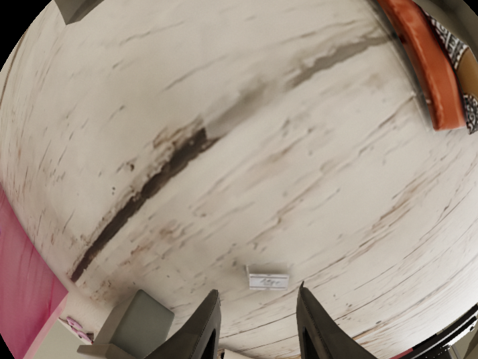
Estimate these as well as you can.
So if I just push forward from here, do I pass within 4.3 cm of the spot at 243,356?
No
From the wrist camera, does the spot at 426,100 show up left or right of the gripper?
Right!
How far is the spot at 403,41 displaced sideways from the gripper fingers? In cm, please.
Estimate: 6.0 cm right.
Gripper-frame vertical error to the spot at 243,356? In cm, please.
You'd move 10.6 cm down.
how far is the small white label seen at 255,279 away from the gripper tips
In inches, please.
That's about 0.5 in.
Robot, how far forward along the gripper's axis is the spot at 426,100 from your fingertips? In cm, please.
Roughly 0.8 cm ahead of the tips.
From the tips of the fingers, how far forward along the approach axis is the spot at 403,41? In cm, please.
0.8 cm forward.
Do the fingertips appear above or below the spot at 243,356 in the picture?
In the picture, the fingertips are above the spot at 243,356.
